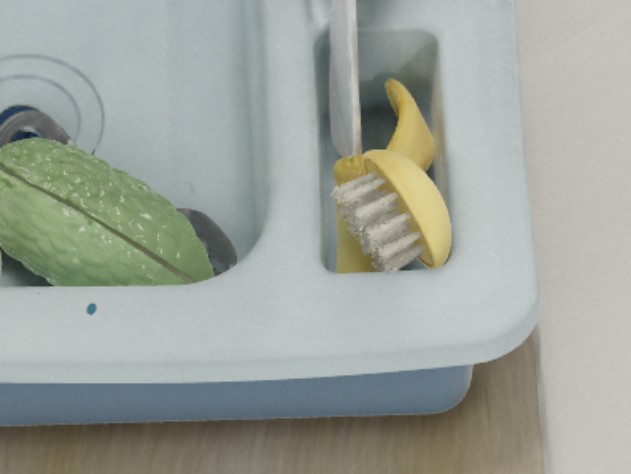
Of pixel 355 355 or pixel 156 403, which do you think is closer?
pixel 355 355

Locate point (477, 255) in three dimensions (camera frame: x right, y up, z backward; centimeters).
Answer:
(5.0, -0.6, -78.0)

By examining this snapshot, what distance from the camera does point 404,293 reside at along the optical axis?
773mm

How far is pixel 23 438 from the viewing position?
0.85m

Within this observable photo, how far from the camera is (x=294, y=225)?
787mm

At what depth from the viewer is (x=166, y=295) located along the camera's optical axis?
2.537 feet

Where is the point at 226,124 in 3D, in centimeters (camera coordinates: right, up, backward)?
(-3.1, 3.9, -88.2)

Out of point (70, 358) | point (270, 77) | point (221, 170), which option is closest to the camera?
point (70, 358)

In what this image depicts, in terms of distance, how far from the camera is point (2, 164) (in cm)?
83.3

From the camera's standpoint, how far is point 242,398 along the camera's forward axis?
830 mm

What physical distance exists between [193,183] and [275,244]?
0.09 meters

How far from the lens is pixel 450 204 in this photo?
793 mm

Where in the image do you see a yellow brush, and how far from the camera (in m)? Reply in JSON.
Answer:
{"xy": [387, 212], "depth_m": 0.779}

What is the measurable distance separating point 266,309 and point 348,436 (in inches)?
3.58

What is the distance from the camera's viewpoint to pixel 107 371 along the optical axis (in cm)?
77.0

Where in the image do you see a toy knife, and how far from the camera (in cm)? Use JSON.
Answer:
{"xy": [340, 35], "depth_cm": 81.5}

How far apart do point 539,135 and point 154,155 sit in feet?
0.48

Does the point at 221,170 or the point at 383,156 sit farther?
the point at 221,170

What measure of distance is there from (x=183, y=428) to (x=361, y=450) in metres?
0.06
